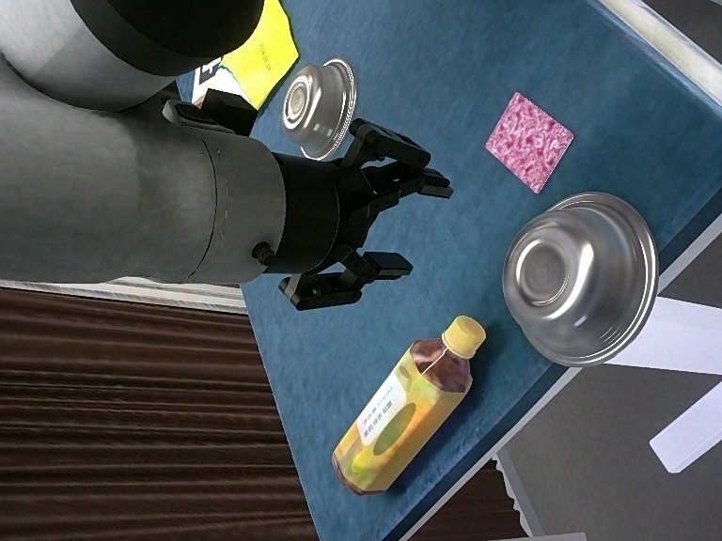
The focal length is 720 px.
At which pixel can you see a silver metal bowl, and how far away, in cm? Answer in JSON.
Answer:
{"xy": [563, 257], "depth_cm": 52.0}

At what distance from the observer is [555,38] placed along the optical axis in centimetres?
61.2

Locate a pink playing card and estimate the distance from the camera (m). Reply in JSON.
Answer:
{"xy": [538, 149], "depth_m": 0.609}

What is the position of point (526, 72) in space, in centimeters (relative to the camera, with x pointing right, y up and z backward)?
(14.6, 17.4, -63.4)

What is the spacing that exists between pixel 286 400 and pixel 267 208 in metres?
0.551

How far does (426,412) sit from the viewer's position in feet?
2.022

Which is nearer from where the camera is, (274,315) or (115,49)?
(115,49)

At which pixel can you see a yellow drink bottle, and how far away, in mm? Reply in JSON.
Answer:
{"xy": [407, 428], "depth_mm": 629}

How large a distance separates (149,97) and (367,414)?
37.8cm

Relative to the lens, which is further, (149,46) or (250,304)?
(250,304)

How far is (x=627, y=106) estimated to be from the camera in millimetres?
542

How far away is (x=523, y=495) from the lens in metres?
1.368

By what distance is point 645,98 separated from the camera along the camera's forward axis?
0.531 m

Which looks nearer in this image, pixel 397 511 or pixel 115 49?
pixel 115 49

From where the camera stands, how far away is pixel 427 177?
1.664ft

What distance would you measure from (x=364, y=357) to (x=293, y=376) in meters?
0.152

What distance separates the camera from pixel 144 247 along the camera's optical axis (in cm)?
35.3

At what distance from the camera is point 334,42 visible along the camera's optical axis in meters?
0.927

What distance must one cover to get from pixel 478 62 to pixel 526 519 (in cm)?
93.9

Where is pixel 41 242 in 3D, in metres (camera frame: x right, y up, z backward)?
(-0.140, 0.012, -0.316)
